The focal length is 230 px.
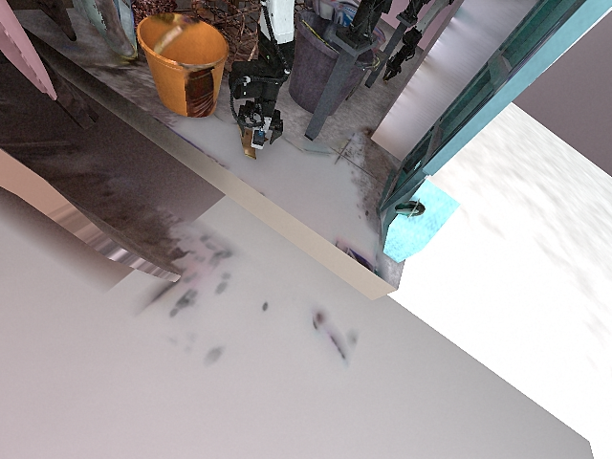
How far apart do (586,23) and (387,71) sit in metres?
1.303

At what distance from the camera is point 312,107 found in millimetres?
964

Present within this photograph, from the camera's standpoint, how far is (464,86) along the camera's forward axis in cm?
80.7

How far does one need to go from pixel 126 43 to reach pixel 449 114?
1.045 m

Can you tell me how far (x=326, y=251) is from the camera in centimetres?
71.8

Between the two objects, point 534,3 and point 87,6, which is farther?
point 534,3

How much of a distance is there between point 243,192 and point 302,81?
535 millimetres

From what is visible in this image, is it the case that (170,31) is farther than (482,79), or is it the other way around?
(482,79)

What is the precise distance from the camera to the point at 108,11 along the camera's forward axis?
1.959 ft

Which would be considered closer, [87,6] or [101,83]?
[87,6]

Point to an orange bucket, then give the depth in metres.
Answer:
(191, 76), 0.586 metres

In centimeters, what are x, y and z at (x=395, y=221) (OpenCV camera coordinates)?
(25.8, -2.3, 65.1)

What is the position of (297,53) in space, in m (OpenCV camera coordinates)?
(-0.031, -0.667, 0.853)

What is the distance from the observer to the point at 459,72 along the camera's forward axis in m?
0.788

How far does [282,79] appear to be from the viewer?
526 millimetres

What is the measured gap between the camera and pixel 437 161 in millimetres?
610

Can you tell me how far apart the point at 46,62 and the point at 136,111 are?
0.198 metres

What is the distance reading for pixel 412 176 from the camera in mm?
701
